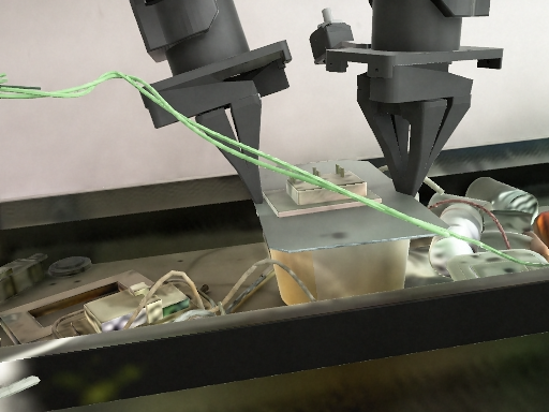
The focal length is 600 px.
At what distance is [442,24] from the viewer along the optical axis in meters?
0.361

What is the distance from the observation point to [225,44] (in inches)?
15.40

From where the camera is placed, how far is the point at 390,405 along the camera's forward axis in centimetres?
27.5

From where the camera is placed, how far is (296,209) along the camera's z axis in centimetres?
39.0

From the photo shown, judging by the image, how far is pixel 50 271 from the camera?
54.7cm

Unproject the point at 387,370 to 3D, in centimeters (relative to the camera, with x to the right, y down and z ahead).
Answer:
(5.1, 7.4, 26.9)

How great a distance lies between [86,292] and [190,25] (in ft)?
0.774

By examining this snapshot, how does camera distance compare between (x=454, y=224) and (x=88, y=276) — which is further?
(x=88, y=276)

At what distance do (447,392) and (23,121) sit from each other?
45.4 cm

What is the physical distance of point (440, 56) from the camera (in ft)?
1.184

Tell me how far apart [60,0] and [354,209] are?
1.111 feet

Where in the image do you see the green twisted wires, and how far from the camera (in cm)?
[28,96], 32.0 cm

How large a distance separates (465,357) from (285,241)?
0.394 ft

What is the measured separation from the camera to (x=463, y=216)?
500 mm

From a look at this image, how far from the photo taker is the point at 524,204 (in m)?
0.546

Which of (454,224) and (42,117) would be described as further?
(42,117)

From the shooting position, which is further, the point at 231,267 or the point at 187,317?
the point at 231,267

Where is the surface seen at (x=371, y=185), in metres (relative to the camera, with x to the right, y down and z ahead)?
(0.073, -0.016, 0.446)
